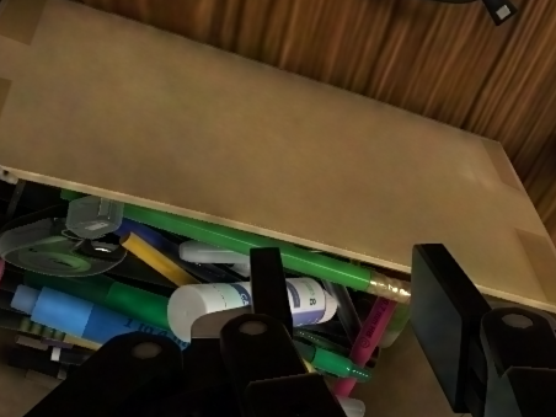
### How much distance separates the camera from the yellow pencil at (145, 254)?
0.287 metres.

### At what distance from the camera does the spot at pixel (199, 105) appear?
0.258 metres.

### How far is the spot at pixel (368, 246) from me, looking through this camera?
0.239 metres.

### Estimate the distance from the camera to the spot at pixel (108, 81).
0.245 metres.

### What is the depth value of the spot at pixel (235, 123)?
0.259 metres.

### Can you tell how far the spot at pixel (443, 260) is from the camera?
0.160 metres.

